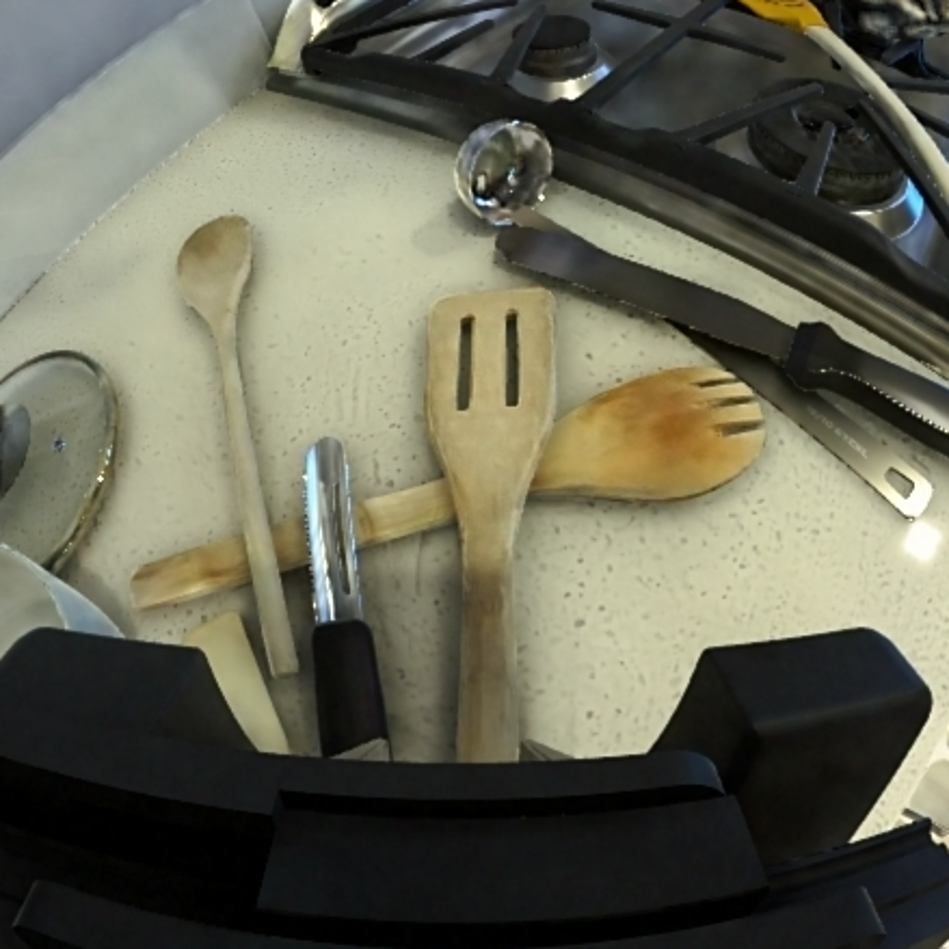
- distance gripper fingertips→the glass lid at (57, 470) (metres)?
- 0.268 metres in a straight line.
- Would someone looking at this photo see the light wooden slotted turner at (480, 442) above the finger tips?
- Yes.
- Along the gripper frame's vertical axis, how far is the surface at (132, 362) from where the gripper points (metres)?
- It's 0.045 metres up in the gripper's frame.
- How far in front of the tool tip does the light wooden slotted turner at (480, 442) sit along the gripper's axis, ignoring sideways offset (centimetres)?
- 12.3 centimetres from the fingertips.
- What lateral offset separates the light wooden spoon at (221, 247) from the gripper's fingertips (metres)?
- 0.151 metres left or so.
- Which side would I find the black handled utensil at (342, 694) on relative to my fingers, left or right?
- From what I can see, left.
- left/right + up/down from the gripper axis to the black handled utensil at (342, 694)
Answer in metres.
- Move 0.040 metres left and 0.033 metres down.
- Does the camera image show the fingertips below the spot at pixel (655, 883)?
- No.
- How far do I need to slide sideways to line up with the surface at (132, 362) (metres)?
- It comes to 0.198 metres left.
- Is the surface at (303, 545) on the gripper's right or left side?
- I'd say left.
